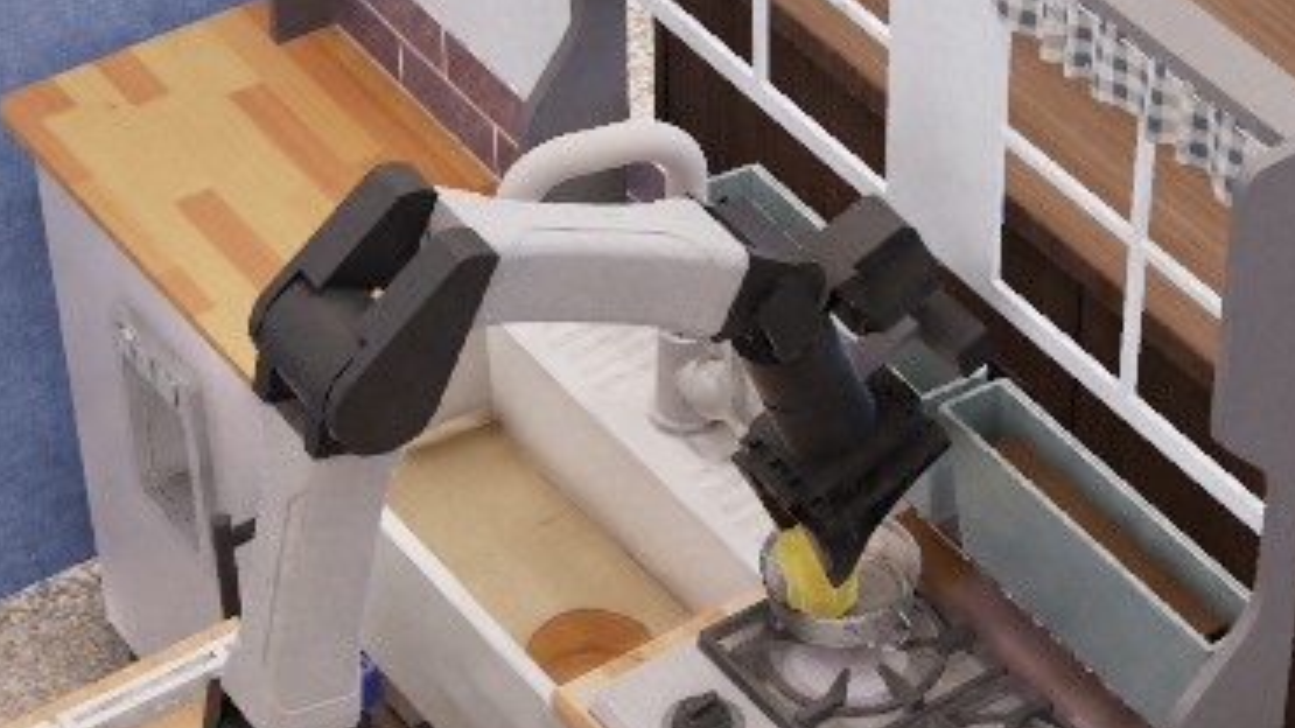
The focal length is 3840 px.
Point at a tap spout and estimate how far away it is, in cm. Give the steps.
Pixel: (673, 155)
Edges: (522, 161), (703, 161)
Size in the image = 703 - 522 = 181 px
Real size ~ 11.3 cm
Depth = focal length * real size / size in the image = 3840 * 11.3 / 181 = 239.7 cm
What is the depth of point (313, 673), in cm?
204.1
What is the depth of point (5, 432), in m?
2.937
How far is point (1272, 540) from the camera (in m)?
2.098
